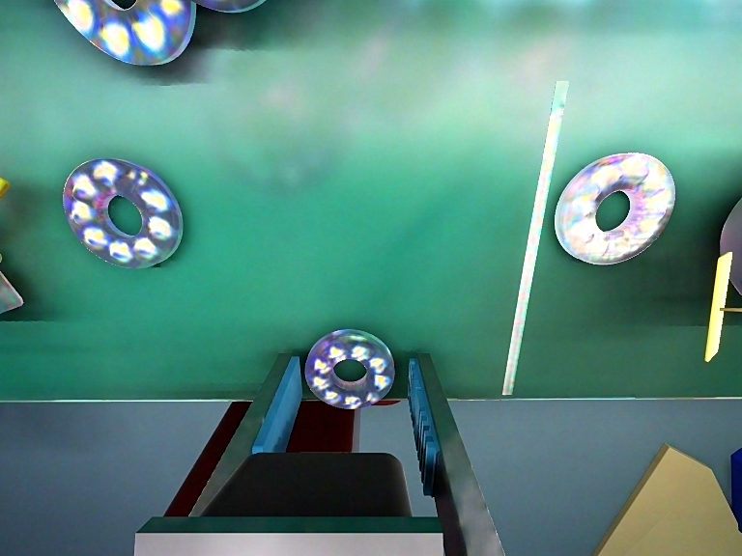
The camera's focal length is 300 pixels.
<question>From the iridescent ring @ <330, 387>, how far is the pale ring @ <573, 216>?
(A) 68 mm (B) 122 mm</question>
<answer>B</answer>
<question>For my lab report, what is the width of the iridescent ring @ <330, 387>?
(A) 21 mm (B) 40 mm</question>
<answer>B</answer>
<question>Tell me which of the iridescent ring @ <330, 387> and the pale ring @ <573, 216> is more distant from the lens.
(A) the pale ring (B) the iridescent ring</question>
<answer>B</answer>
